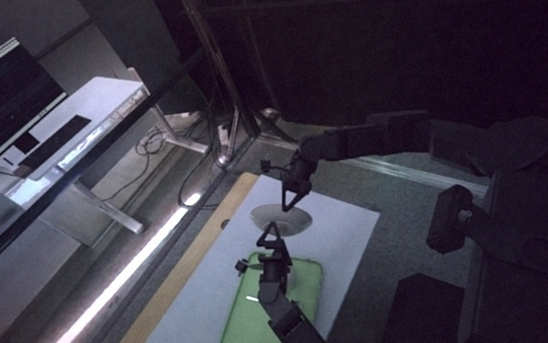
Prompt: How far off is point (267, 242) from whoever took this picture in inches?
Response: Roughly 30.4 in.

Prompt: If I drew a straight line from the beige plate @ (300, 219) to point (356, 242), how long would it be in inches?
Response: Roughly 11.5 in.

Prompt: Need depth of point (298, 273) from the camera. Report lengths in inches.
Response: Roughly 39.7 in.

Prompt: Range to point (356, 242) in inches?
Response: Roughly 40.5 in.

